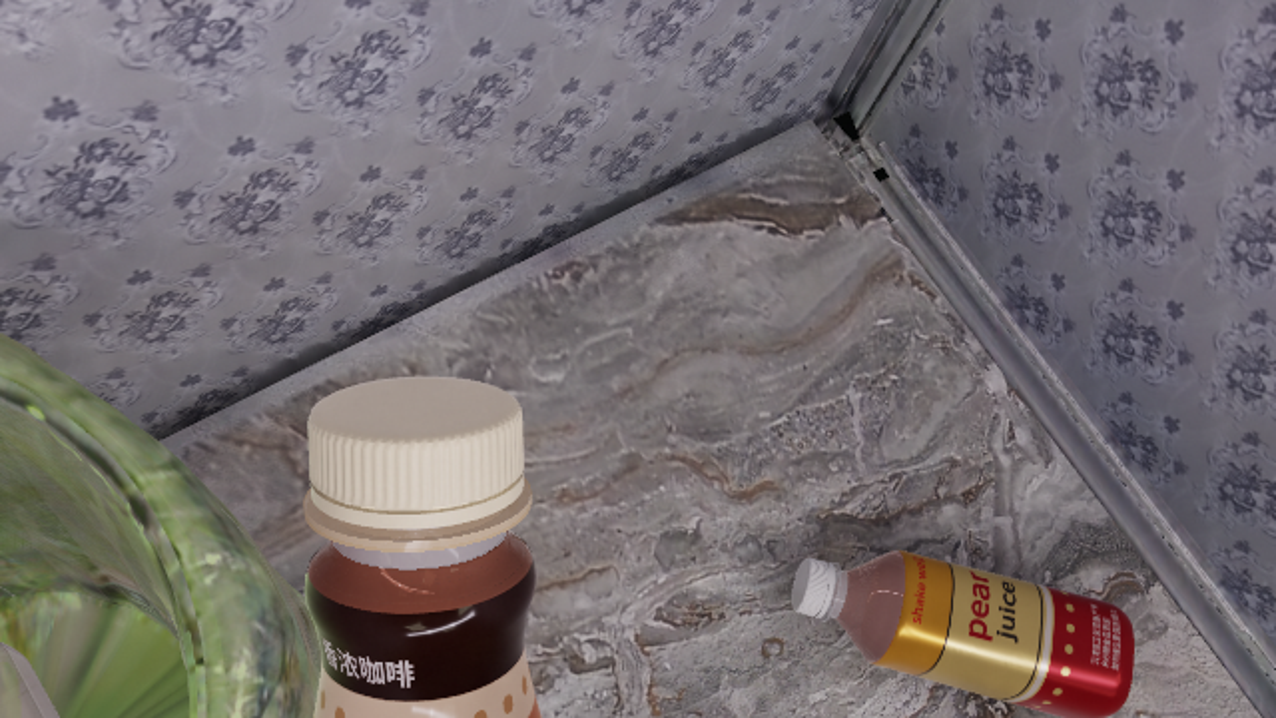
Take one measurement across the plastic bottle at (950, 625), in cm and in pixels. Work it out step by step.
Real span ~ 16.5 cm
Endpoints: (831, 596), (1134, 671)
Apparent span = sqrt((1134 - 831)**2 + (671 - 596)**2) = 312 px
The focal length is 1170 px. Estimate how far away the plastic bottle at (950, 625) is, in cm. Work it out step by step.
Distance from the camera = focal length * real span / apparent span = 1170 * 16.5 / 312 = 61.9 cm
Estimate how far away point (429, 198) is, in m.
0.625
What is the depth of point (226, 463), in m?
0.646
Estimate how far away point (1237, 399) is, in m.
0.695
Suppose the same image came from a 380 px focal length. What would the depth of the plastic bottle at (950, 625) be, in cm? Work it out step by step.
Distance from the camera = focal length * real span / apparent span = 380 * 16.5 / 312 = 20.1 cm
